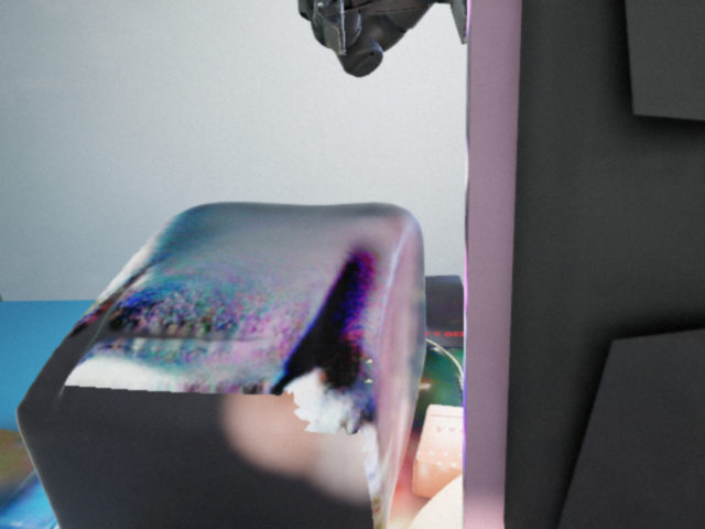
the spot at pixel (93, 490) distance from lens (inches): 11.5
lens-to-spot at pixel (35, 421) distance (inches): 11.0
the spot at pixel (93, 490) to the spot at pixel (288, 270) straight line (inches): 7.1
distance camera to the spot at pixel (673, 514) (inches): 6.5
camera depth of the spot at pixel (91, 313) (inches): 13.2
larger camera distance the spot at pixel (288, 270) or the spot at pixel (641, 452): spot at pixel (288, 270)
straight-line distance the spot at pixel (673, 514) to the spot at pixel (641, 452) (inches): 1.2
